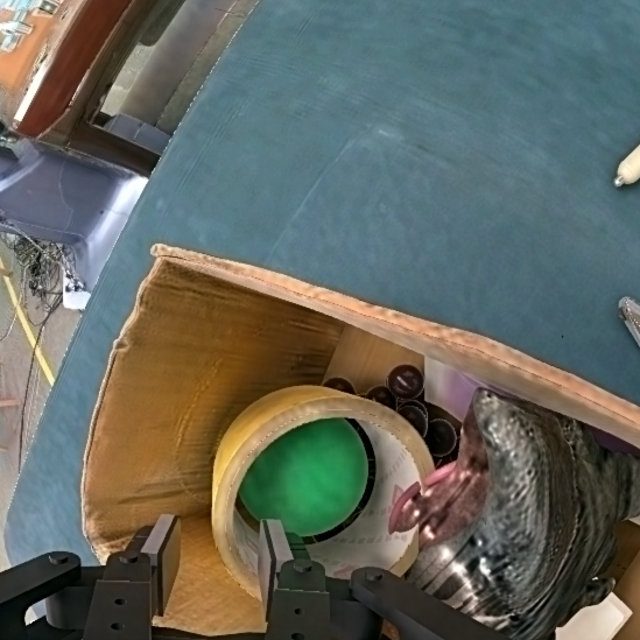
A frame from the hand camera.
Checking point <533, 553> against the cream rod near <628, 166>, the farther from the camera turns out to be the cream rod near <628, 166>.
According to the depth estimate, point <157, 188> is 360 mm from the camera.
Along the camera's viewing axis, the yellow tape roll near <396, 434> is 152 mm out.
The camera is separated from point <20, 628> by 57 mm.
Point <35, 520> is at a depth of 422 mm.
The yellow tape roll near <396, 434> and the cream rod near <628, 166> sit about 200 mm from each other.
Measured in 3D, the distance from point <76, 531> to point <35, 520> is 115 mm.
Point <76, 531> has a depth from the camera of 376 mm.
